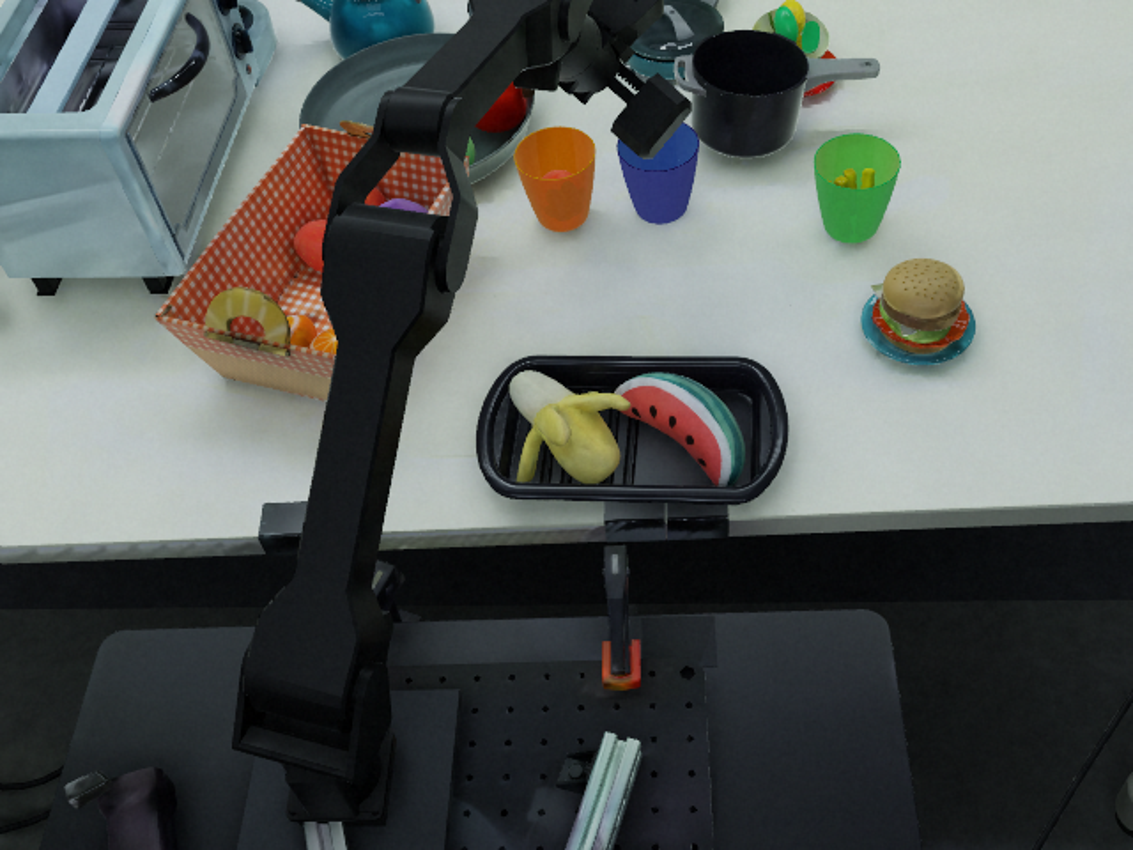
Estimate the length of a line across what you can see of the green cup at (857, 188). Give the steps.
Real size ≈ 10.0 cm
Edges: (857, 133), (857, 242)
Size in the image = 242 - 133 = 109 px
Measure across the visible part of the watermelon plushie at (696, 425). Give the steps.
Real size ≈ 12.2 cm
Edges: (635, 377), (745, 463)
Size in the image = √((745 - 635)² + (463 - 377)²) = 140 px
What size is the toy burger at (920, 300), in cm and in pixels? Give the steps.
Real size ≈ 8.1 cm
Edges: (920, 258), (920, 353)
Size in the image = 353 - 258 = 95 px
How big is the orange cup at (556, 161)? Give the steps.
Real size ≈ 9.9 cm
Edges: (545, 127), (578, 226)
Size in the image = √((578 - 545)² + (226 - 127)²) = 104 px
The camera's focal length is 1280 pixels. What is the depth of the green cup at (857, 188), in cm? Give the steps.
Distance from the camera = focal length · real size / size in the image = 1280 · 10.0 / 109 = 117.4 cm
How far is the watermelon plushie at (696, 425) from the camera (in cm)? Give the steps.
Distance from the camera = focal length · real size / size in the image = 1280 · 12.2 / 140 = 111.5 cm
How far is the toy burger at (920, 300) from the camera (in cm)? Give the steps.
Distance from the camera = focal length · real size / size in the image = 1280 · 8.1 / 95 = 109.1 cm
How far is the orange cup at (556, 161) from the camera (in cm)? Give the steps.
Distance from the camera = focal length · real size / size in the image = 1280 · 9.9 / 104 = 121.8 cm
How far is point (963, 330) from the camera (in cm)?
109.9
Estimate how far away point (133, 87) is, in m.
1.13
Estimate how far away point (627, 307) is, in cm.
118.6
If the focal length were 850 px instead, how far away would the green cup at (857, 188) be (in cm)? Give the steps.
Distance from the camera = focal length · real size / size in the image = 850 · 10.0 / 109 = 78.0 cm
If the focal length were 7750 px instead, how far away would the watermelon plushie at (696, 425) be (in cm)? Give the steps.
Distance from the camera = focal length · real size / size in the image = 7750 · 12.2 / 140 = 675.4 cm
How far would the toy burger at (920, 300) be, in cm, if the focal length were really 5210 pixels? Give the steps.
Distance from the camera = focal length · real size / size in the image = 5210 · 8.1 / 95 = 444.2 cm
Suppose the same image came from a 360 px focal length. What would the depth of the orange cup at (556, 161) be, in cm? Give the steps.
Distance from the camera = focal length · real size / size in the image = 360 · 9.9 / 104 = 34.3 cm
